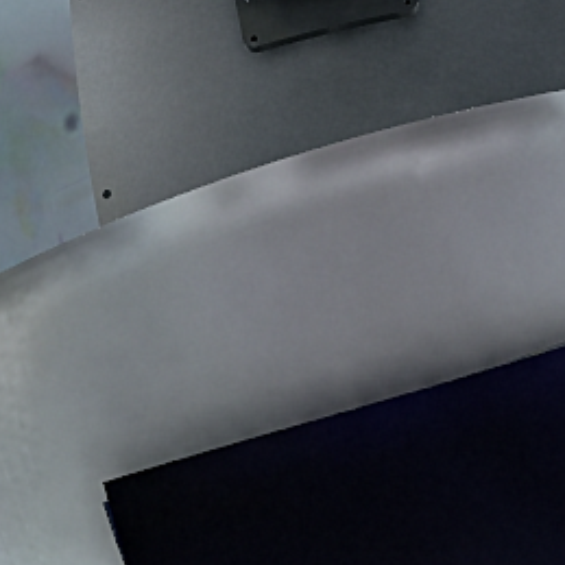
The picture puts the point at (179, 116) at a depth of 58 cm.
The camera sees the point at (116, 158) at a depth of 59 cm.
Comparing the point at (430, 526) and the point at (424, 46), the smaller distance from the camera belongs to the point at (430, 526).
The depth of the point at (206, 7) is 58 cm.
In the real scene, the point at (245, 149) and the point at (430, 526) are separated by 48 cm, point to point.
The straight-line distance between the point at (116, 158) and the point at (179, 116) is 8 cm.
